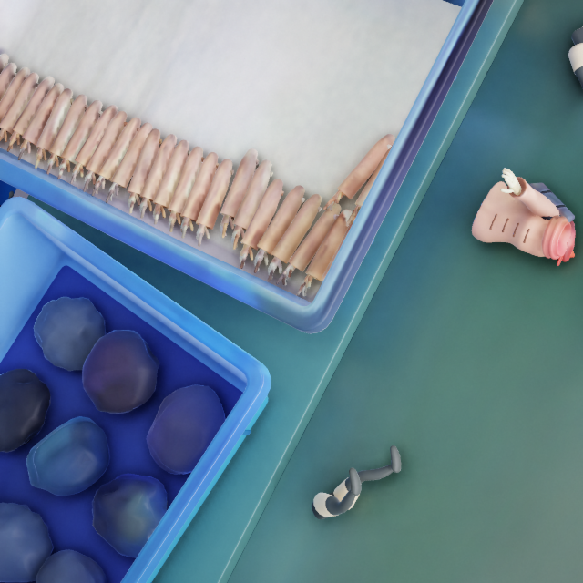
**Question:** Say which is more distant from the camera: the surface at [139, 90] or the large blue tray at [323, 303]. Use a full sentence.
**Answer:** Of the pair the surface at [139, 90] and the large blue tray at [323, 303], the one farther out is the surface at [139, 90].

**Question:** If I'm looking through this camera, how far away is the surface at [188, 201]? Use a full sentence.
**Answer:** Seen from the camera, the surface at [188, 201] lies at a depth of 1033 mm.

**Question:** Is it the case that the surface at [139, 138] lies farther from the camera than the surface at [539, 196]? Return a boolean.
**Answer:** True

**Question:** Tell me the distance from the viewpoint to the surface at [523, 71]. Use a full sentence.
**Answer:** The z-distance from the camera to the surface at [523, 71] is 991 mm.

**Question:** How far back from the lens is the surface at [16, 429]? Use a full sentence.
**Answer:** As far as I can tell, the surface at [16, 429] is 1054 mm from the camera.

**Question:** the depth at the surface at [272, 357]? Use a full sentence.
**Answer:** In this image, the depth of the surface at [272, 357] is roughly 1001 mm.

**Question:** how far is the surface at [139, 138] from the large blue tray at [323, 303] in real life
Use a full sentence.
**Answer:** The direct distance between the large blue tray at [323, 303] and the surface at [139, 138] works out to 288 mm.

